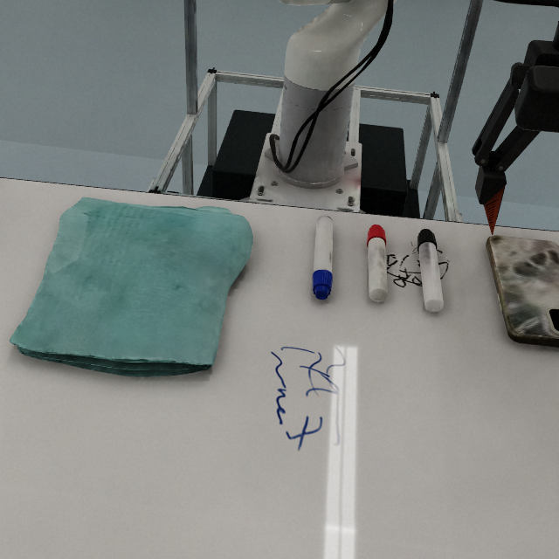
Q1. distance from camera to the red-capped marker @ [380, 295], in millimetres? Tell me briefly.
A1. Looks like 651 mm.

Q2. For a 80 mm opening, is the green towel narrow enough?
A2. no

Q3. Depth reading at the blue-capped marker @ [324, 263], in millimetres? Tell me briefly.
A3. 665 mm from the camera.

Q4. i need the depth for the green towel
[millimetres] Tell me briefly.
A4. Around 579 mm.

Q5. Kindly provide the distance between the black-capped marker @ [430, 251] and the green towel @ [165, 314]. [millimetres] Tell me briefly.
A5. Looks like 288 mm.

